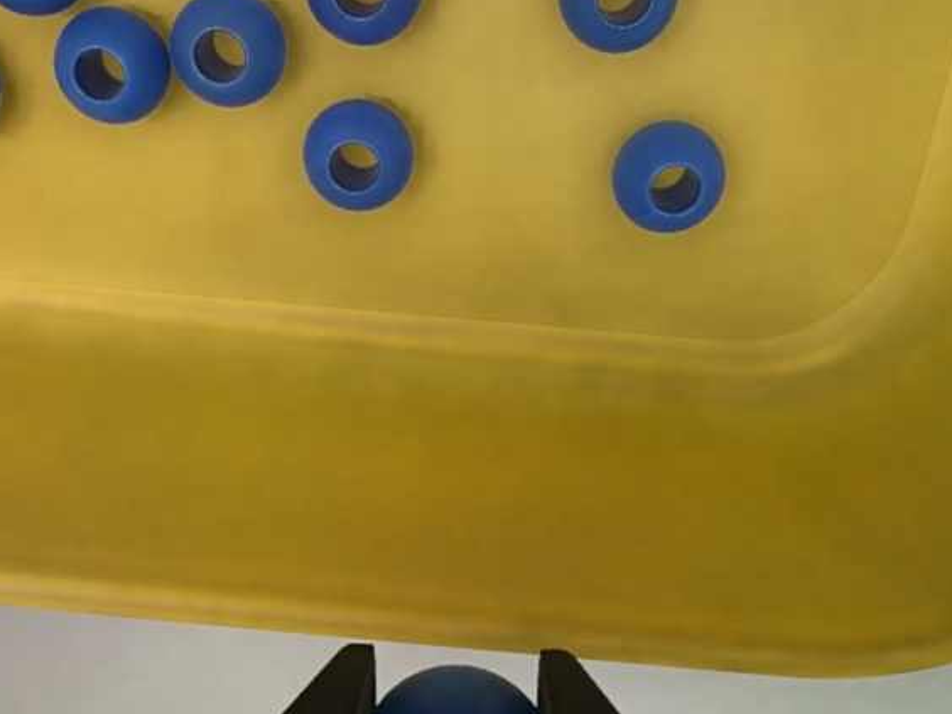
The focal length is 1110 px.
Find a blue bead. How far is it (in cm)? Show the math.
Location: (86, 59)
Edges: (72, 105), (152, 25)
Size in the image = sqrt((152 - 72)^2 + (105 - 25)^2) = 113 px
Real size: about 1.8 cm
Depth = focal length * real size / size in the image = 1110 * 1.8 / 113 = 17.7 cm
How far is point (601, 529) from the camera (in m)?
0.173
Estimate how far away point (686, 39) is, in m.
0.185
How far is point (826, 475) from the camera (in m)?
0.185
